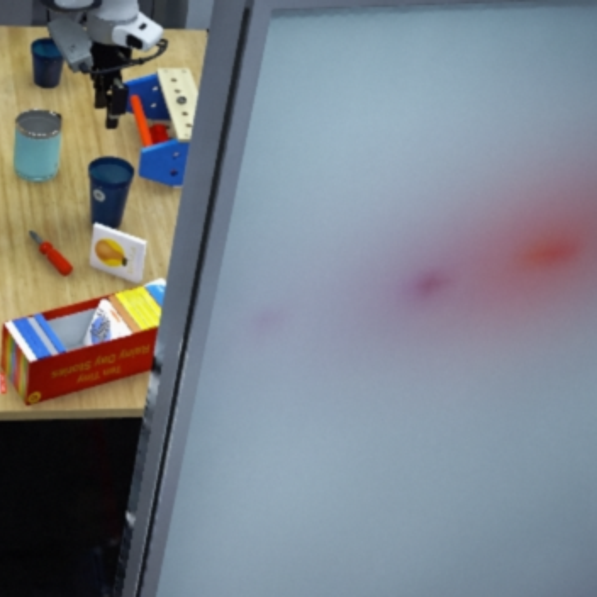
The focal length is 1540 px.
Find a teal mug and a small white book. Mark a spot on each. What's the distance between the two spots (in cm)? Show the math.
Teal mug: pixel (38, 129), depth: about 300.5 cm
Small white book: pixel (126, 255), depth: about 276.0 cm
Offset in the image plane: about 31.1 cm
Depth offset = 300.5 - 276.0 = 24.5 cm
Straight-line distance = sqrt(offset in the image plane^2 + depth offset^2) = sqrt(31.1^2 + 24.5^2) = 39.6 cm
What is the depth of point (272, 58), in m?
1.517
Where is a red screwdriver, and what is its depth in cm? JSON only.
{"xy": [63, 267], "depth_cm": 276.7}
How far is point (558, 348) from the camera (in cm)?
194.9
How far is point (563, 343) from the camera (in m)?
1.946
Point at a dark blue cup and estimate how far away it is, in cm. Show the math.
Location: (100, 170)
Edges: (90, 192), (128, 192)
Size in the image = 128 - 90 = 38 px
Real size: about 7.0 cm
Distance = focal length * real size / size in the image = 1540 * 7.0 / 38 = 283.7 cm
